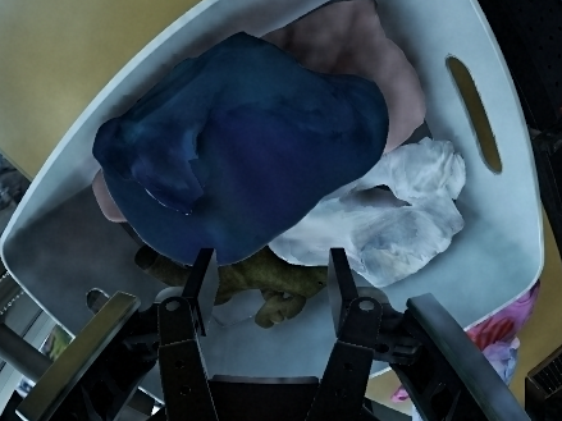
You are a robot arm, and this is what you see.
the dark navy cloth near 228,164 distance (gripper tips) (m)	0.067
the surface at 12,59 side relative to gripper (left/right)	left
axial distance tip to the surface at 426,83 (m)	0.135
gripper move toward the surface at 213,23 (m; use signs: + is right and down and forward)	-0.034, -0.118, +0.052
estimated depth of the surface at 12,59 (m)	0.231
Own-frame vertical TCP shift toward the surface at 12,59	up
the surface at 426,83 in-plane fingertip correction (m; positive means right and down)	+0.129, -0.089
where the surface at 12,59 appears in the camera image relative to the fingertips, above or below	above
